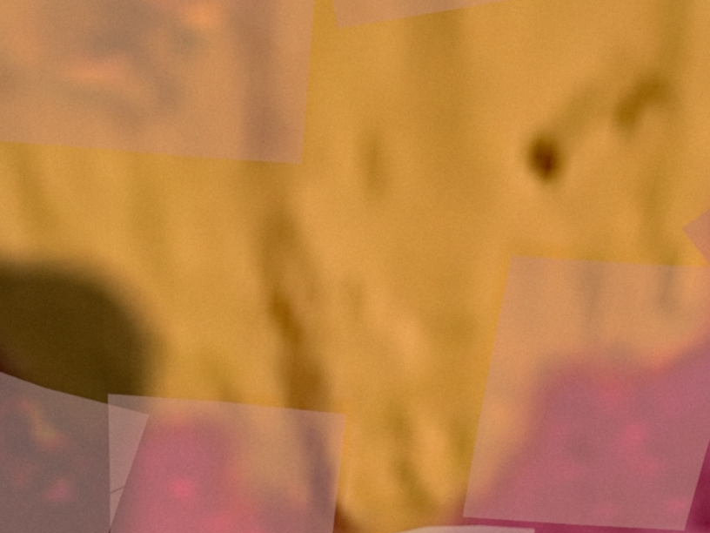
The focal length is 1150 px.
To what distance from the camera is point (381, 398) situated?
0.10 meters

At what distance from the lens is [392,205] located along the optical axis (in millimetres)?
93

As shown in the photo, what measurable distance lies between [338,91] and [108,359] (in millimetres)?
31

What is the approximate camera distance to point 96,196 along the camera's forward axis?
9.2 cm

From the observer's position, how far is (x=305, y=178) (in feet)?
0.30

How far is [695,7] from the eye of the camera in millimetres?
86

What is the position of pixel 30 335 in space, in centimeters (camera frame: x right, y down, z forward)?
(-2.8, 0.6, 9.8)

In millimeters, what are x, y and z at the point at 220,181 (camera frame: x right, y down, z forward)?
(-11, -7, 92)

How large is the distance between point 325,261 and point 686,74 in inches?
1.25

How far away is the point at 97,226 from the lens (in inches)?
3.69

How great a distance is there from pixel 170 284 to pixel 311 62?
0.02 metres

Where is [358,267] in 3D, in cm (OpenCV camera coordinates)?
(0.0, 0.0, 9.6)

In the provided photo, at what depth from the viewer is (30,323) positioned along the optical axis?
0.321 ft

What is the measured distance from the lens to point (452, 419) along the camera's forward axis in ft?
0.34

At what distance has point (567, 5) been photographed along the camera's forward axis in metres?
0.09

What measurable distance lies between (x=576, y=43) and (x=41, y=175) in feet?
0.14

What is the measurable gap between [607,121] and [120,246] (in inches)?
1.59

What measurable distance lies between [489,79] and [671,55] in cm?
1.4
